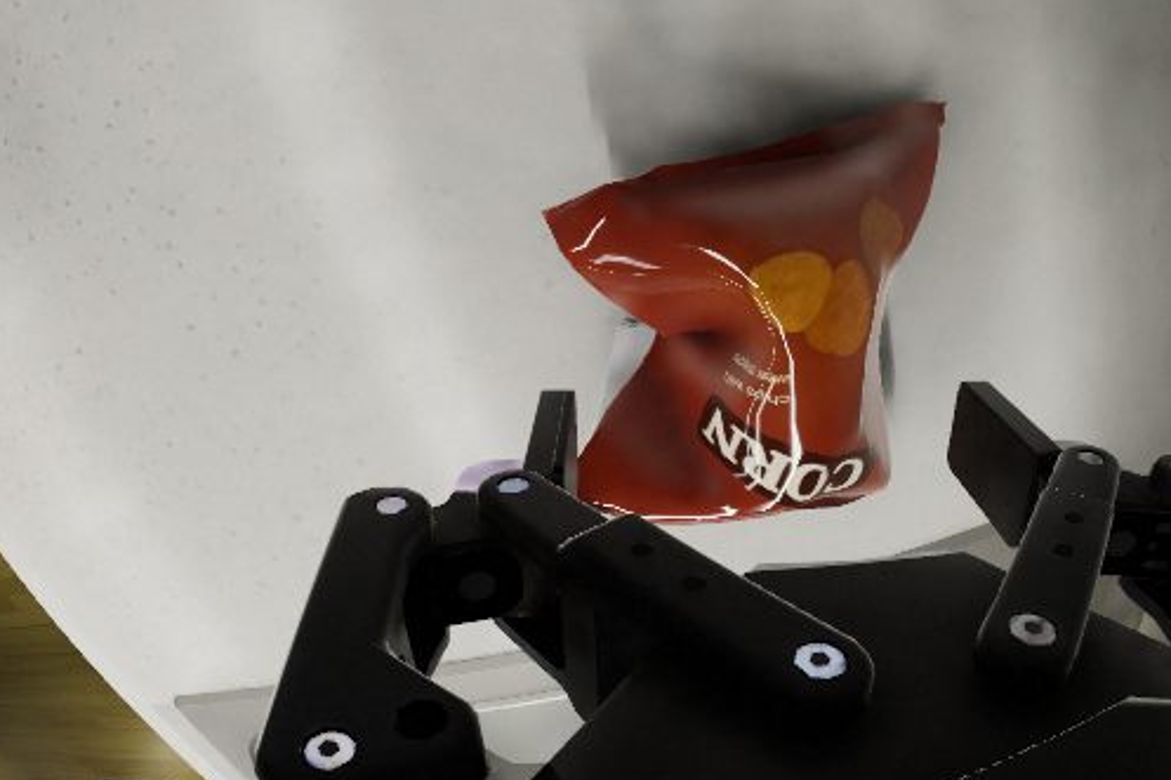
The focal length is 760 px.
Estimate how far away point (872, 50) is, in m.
0.231
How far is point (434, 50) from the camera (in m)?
0.221
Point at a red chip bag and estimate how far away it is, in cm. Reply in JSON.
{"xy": [731, 331], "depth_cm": 22.4}
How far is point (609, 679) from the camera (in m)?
0.097
